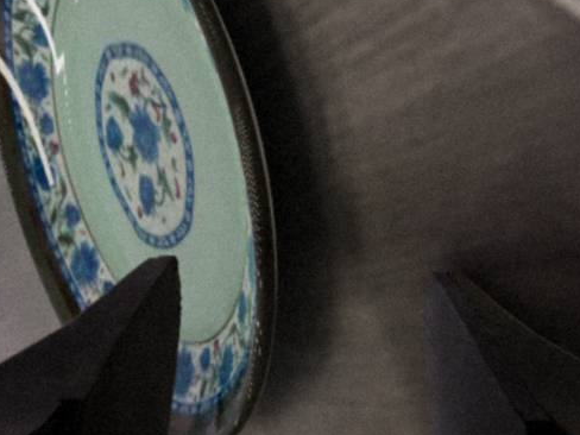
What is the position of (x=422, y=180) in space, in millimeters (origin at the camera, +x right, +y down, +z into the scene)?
(23, -6, 153)

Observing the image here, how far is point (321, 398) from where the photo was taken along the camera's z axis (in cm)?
20.0

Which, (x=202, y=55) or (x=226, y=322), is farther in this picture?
(x=226, y=322)

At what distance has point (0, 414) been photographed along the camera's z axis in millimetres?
85

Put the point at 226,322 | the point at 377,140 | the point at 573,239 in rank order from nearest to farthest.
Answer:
the point at 573,239, the point at 377,140, the point at 226,322

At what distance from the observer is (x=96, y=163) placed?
0.260 m

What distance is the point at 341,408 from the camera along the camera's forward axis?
194 millimetres

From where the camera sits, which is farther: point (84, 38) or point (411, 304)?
point (84, 38)

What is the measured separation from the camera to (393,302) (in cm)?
16.9

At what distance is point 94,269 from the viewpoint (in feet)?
0.897

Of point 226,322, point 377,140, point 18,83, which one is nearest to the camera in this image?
point 377,140

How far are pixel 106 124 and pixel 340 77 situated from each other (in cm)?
10.2

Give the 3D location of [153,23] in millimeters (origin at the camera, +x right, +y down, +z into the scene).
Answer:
(-32, -46, 208)

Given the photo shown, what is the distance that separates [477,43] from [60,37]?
0.155 m

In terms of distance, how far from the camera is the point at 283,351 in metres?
0.209

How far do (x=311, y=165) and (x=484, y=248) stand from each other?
0.152 feet

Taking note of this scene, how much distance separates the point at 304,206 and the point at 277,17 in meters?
0.039

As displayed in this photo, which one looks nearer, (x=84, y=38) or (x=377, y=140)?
(x=377, y=140)

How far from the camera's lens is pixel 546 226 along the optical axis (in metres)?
0.133

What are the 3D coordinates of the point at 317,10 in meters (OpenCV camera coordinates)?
(0.005, -0.039, 0.164)

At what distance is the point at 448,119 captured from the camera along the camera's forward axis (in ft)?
0.473

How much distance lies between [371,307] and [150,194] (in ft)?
0.272
